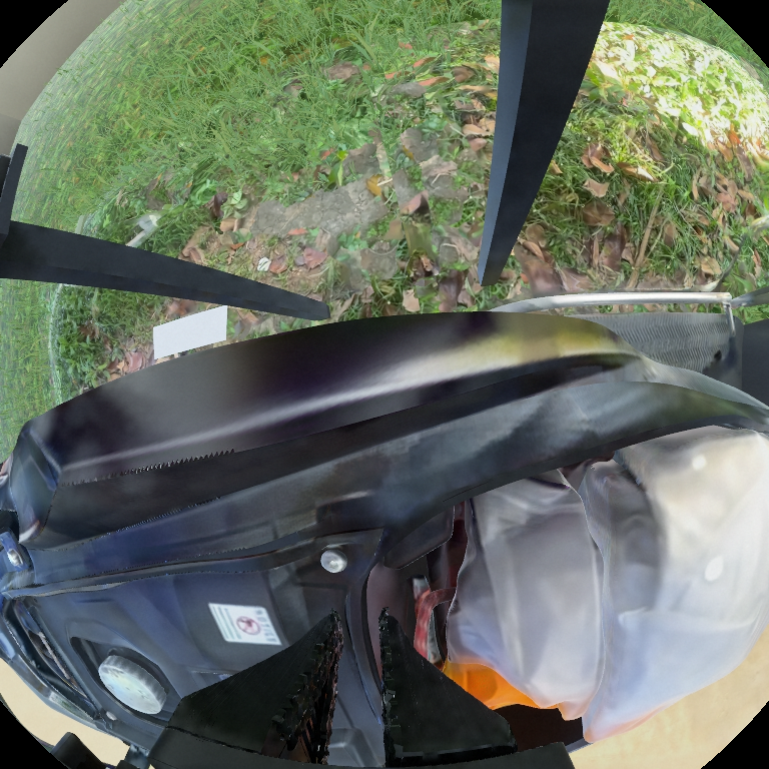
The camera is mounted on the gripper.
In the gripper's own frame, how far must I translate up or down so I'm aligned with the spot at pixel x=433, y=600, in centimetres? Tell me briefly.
Go 6.5 cm down.
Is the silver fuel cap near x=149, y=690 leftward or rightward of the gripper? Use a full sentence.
From the hand's current position, the silver fuel cap near x=149, y=690 is to the left.
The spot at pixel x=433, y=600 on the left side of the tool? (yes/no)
no
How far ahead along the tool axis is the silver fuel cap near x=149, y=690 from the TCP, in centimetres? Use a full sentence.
The remaining forward travel before the fingers are even with the silver fuel cap near x=149, y=690 is 2.8 cm.
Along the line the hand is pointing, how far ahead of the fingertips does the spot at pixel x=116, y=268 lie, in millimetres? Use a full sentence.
The along-axis distance from the fingertips to the spot at pixel x=116, y=268 works out to 196 mm.
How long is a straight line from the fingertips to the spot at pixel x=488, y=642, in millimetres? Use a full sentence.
From the end effector fingertips to the spot at pixel x=488, y=642 it is 129 mm.
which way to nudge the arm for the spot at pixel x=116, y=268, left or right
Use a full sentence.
For alignment with the spot at pixel x=116, y=268, the direction of travel is left.
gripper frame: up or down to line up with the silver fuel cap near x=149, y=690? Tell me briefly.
Move the gripper down.
